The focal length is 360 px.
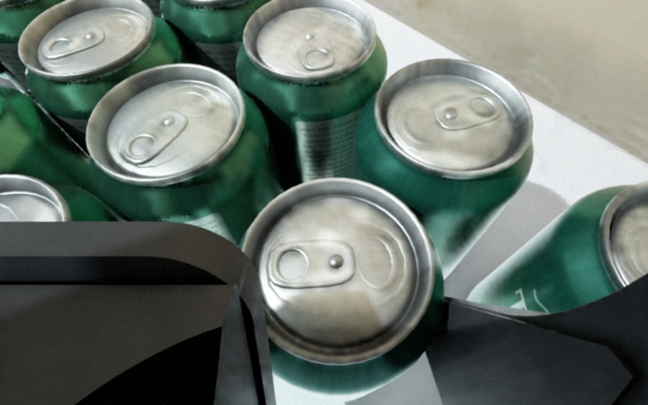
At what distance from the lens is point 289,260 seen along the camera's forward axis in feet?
0.343

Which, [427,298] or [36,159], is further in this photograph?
[36,159]

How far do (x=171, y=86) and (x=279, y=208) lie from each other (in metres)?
0.069

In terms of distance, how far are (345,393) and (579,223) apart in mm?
88

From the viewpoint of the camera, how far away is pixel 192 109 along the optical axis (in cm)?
13.2

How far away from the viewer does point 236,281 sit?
20 mm

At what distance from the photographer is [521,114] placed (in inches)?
5.06

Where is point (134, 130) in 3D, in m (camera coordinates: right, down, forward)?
(-0.066, -0.025, 0.127)

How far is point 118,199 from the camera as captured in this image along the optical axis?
0.121 metres

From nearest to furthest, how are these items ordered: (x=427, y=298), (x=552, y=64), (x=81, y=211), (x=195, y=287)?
(x=195, y=287) < (x=427, y=298) < (x=81, y=211) < (x=552, y=64)

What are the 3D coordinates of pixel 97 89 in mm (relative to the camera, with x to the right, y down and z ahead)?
(-89, -44, 143)

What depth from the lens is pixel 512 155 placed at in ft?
0.395

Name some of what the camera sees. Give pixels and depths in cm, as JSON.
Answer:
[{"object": "green can", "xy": [366, 322], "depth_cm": 9.6}]

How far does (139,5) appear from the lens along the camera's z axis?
16.1 cm

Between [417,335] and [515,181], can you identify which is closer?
[417,335]

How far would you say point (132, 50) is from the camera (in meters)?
0.143

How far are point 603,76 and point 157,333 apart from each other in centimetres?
38.7

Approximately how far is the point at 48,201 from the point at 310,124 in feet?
0.307
